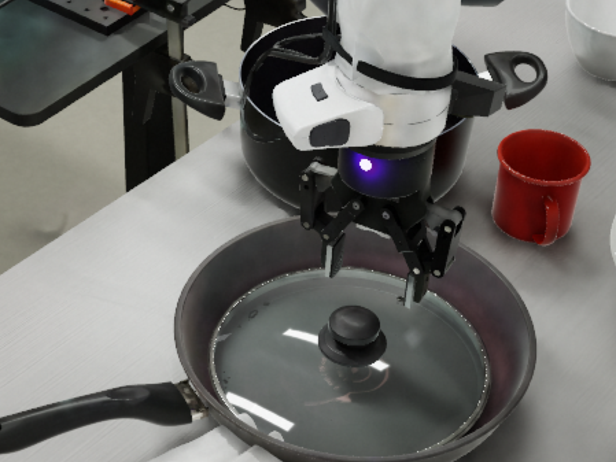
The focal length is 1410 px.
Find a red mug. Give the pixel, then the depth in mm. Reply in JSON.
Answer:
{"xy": [532, 176], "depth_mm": 1450}

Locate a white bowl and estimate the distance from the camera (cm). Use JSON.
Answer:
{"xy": [604, 41], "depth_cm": 159.0}

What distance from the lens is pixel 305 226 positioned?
1.18m

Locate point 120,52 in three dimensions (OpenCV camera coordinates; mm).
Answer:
(-191, -182, 1434)

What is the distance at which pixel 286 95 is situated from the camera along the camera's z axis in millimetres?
1062

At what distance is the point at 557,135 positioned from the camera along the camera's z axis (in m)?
1.42

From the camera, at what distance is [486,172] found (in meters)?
1.50

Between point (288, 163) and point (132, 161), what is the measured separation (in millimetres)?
395

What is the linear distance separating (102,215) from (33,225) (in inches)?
57.48

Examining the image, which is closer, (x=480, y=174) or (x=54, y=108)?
(x=54, y=108)

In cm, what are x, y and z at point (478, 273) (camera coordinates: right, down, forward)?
(15.6, 3.9, 129.6)

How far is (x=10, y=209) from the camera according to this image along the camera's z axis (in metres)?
2.86

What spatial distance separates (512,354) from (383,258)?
0.552 feet

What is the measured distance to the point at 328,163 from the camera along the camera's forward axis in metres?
1.35

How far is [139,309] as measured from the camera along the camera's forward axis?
1299mm

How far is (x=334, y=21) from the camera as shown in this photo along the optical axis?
104.9cm

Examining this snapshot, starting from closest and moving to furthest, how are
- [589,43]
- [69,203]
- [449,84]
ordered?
[449,84]
[589,43]
[69,203]

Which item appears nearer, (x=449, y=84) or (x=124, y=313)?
(x=449, y=84)

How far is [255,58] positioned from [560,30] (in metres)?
0.44
